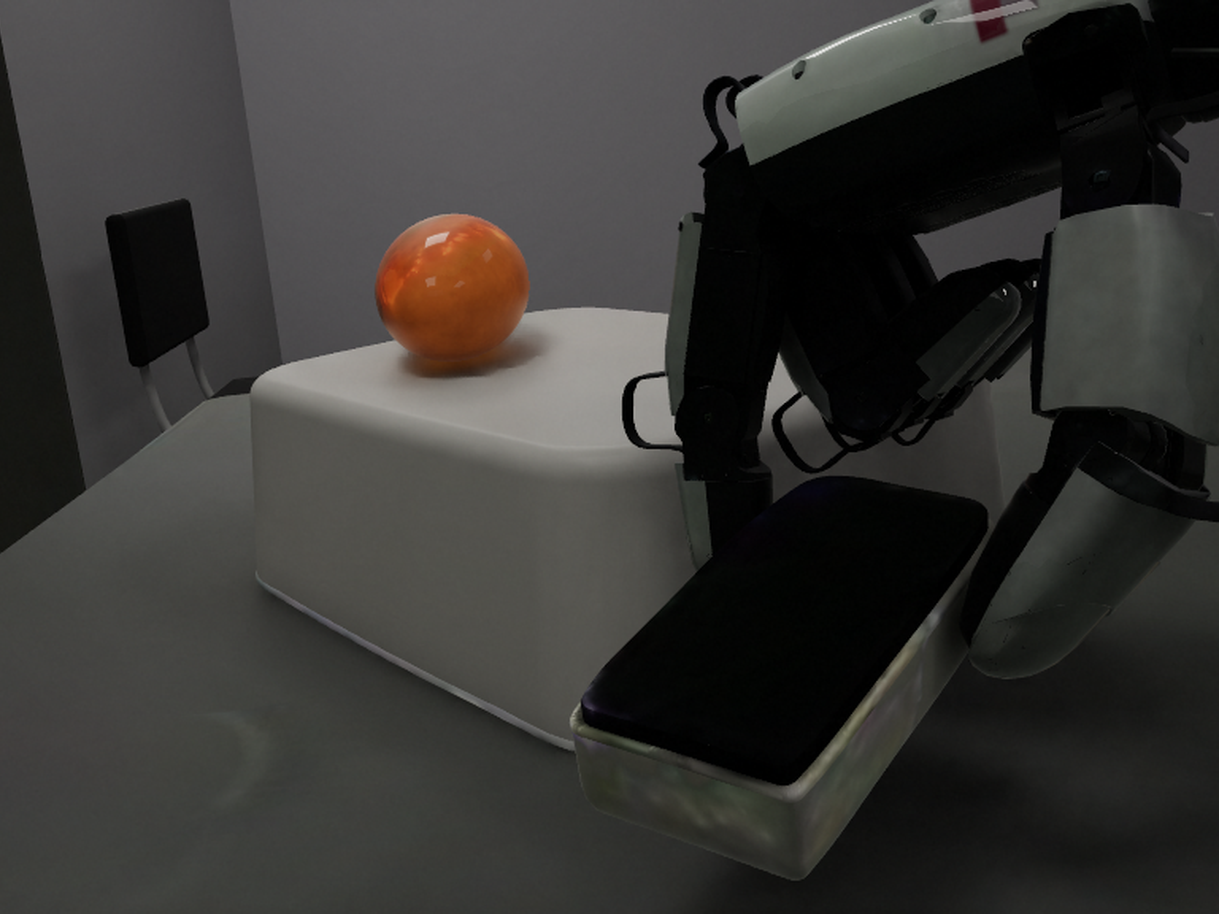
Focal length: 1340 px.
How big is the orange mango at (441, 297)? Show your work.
Real size ≈ 6.3 cm
Endpoints: (397, 342), (506, 234)
Size in pixels = √((506 − 397)² + (342 − 234)²) = 153 px
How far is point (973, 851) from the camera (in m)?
0.324
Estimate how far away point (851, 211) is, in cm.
30.5
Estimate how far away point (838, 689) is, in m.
0.258
